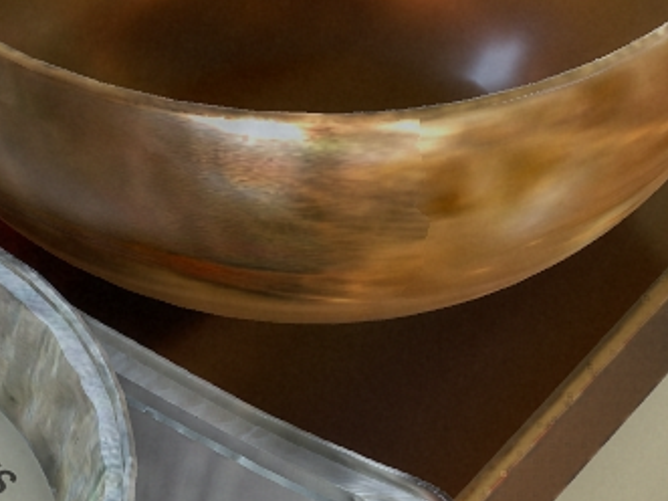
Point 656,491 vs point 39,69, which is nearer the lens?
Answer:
Point 39,69 is closest.
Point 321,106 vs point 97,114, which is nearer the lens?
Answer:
Point 97,114 is closest.
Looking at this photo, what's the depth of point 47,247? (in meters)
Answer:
That's 1.24 m.
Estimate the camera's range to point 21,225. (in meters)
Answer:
1.23 m, roughly.
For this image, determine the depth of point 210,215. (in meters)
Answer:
Maybe 1.18 m.
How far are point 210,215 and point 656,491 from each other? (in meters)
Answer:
That's roughly 0.40 m.
